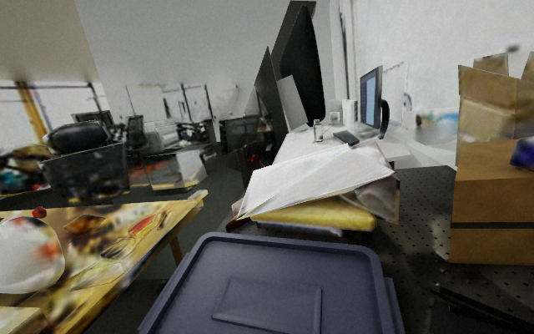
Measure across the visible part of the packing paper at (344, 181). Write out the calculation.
Physical size ≈ 33.8 cm
Edges: (250, 179), (399, 183)
Apparent size = √((399 - 250)² + (183 - 179)²) = 149 px
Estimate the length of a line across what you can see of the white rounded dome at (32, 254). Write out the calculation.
Physical size ≈ 20.3 cm
Edges: (32, 211), (32, 292)
Apparent size = 292 - 211 = 81 px
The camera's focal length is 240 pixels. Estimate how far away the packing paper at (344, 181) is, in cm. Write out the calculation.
Distance = focal length · physical size / apparent size = 240 · 33.8 / 149 = 54.4 cm
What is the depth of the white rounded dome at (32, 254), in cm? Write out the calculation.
Distance = focal length · physical size / apparent size = 240 · 20.3 / 81 = 60.1 cm
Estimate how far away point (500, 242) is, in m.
0.408
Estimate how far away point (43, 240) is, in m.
0.631
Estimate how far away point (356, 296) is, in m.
0.367
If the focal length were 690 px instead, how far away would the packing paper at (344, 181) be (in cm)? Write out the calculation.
Distance = focal length · physical size / apparent size = 690 · 33.8 / 149 = 156.5 cm
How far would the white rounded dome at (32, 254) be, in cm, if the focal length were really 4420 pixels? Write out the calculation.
Distance = focal length · physical size / apparent size = 4420 · 20.3 / 81 = 1107.7 cm
